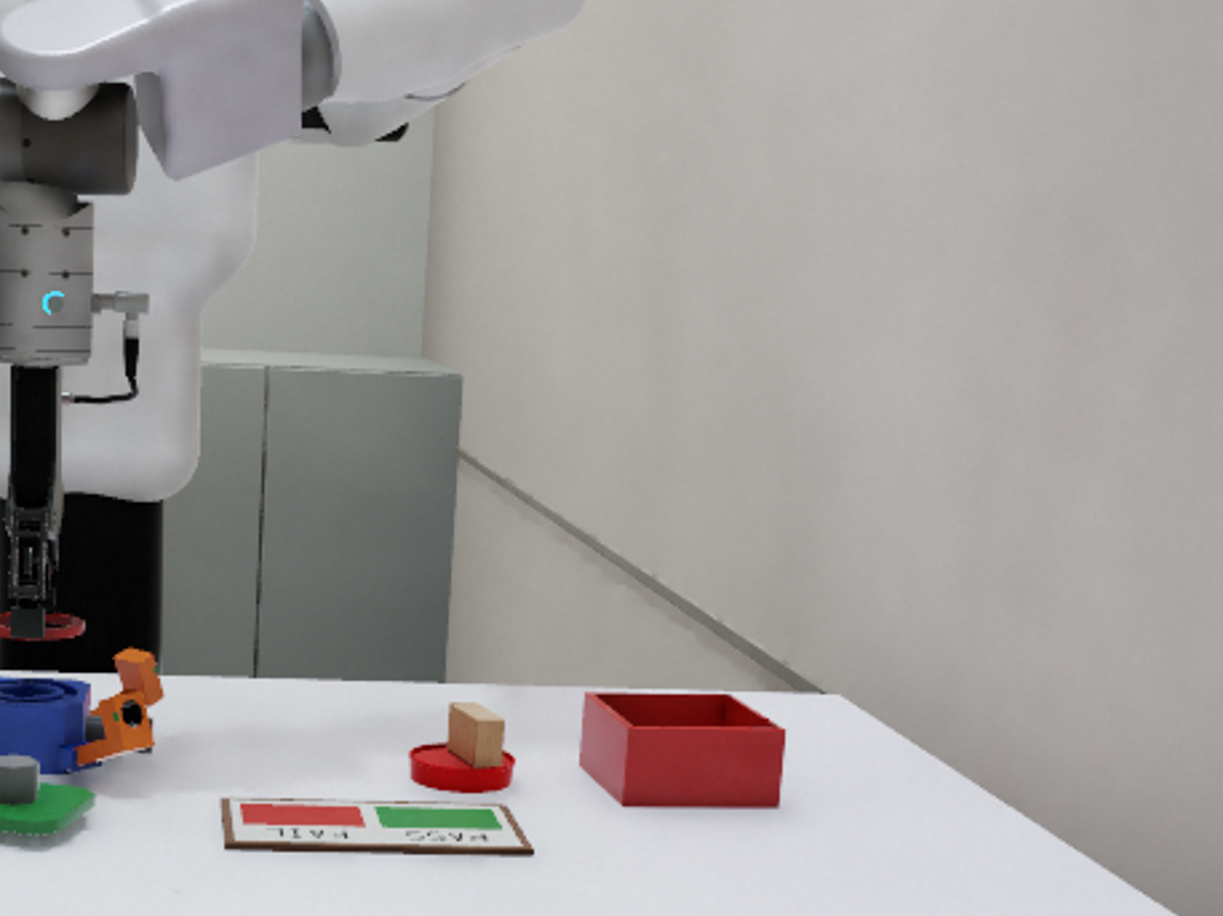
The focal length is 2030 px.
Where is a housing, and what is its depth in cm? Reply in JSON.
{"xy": [73, 743], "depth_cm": 113.4}
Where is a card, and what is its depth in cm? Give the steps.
Position in the image: (473, 831)
Edges: (221, 824), (520, 830)
Apparent size = √((520 - 221)² + (830 - 824)²) = 299 px
True size ≈ 15.6 cm
Depth = focal length × true size / apparent size = 2030 × 15.6 / 299 = 105.9 cm
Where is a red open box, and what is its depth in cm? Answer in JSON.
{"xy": [724, 746], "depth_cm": 112.7}
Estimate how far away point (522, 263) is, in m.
2.807
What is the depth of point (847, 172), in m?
1.510
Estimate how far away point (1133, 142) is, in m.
1.073
